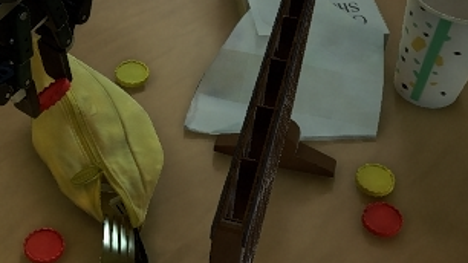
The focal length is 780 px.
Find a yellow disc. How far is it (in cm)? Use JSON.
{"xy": [367, 175], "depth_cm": 65.7}
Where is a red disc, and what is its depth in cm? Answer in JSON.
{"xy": [46, 97], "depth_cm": 55.4}
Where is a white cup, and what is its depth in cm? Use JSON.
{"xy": [448, 32], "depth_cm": 63.5}
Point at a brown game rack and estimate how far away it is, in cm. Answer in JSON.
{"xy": [251, 156], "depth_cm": 40.4}
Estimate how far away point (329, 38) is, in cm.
73.0
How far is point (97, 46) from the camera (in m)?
0.77
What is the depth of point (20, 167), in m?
0.67
